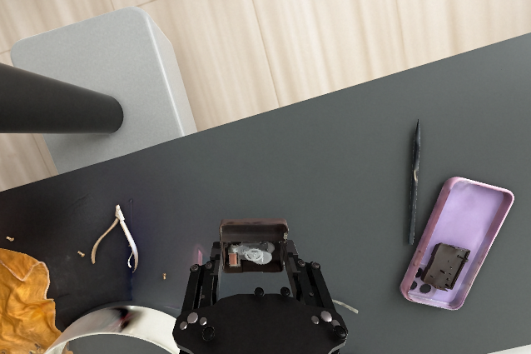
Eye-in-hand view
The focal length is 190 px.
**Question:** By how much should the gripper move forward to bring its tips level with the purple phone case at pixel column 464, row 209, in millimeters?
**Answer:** 61 millimeters

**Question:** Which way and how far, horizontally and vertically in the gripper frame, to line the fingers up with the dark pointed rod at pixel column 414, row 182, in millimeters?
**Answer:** Right: 189 millimeters and up: 34 millimeters

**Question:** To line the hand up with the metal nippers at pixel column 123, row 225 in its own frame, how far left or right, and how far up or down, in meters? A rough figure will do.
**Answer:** Left: 0.15 meters and down: 0.02 meters

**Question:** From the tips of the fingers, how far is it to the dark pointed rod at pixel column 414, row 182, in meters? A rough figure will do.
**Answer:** 0.20 meters

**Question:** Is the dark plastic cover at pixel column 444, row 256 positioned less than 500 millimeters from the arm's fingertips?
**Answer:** Yes

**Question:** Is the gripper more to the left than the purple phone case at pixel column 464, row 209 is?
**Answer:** Yes

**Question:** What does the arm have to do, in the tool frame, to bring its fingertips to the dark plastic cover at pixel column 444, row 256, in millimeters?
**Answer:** Right: 237 millimeters, down: 56 millimeters and forward: 48 millimeters

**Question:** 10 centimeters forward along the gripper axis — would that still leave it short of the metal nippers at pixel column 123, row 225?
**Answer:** No

